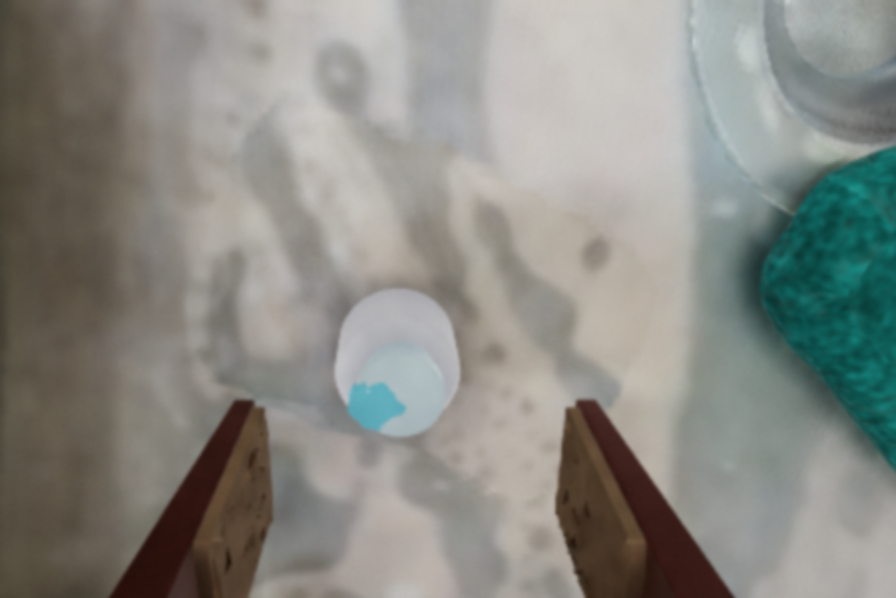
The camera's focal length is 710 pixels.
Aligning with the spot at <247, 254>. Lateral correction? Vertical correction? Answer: left by 41 mm, then up by 22 mm
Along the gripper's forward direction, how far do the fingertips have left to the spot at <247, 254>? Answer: 62 mm
